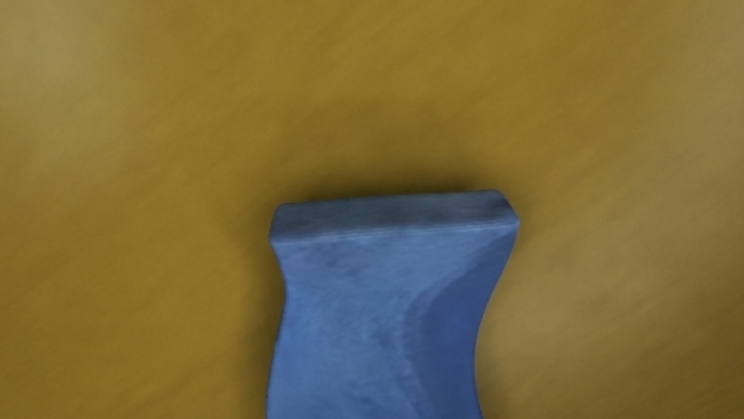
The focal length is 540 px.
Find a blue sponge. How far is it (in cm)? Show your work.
Position in the image: (361, 390)
Opposite edges: (273, 350), (474, 353)
Size in the image = √((474 - 273)² + (353 - 350)²) = 201 px
True size ≈ 5.8 cm
Distance = focal length · true size / size in the image = 540 · 5.8 / 201 = 15.6 cm
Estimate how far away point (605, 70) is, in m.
0.14
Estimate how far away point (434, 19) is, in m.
0.14
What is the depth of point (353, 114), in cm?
14.8
